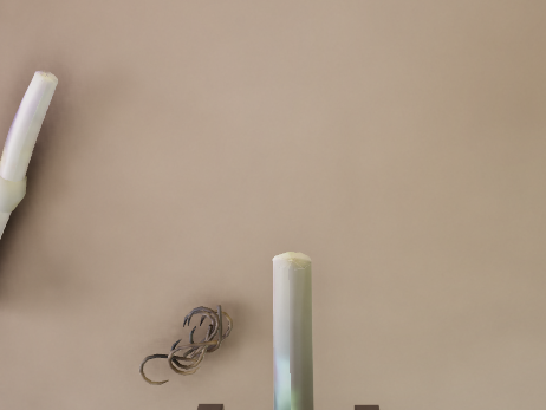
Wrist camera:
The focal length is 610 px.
What's the distance from my viewpoint to the spot at (157, 260) in centimetres? Tell me briefly. That's 16.3 cm.
please estimate depth for the spot at (482, 17)
Use centimetres. Tell me briefly. 13.1 cm, roughly.
How much is the distance from the spot at (201, 170) to the spot at (521, 1) in centimetres? Tell me briefly. Looks like 8.4 cm.
Check if the spot at (422, 84) is closer to camera than the spot at (216, 271). Answer yes or no. yes
Of the spot at (521, 1) and the spot at (201, 170), is the latter farther from the camera? Answer yes or no. yes
is the camera less than 6 cm away from the spot at (183, 85)
Answer yes or no. no
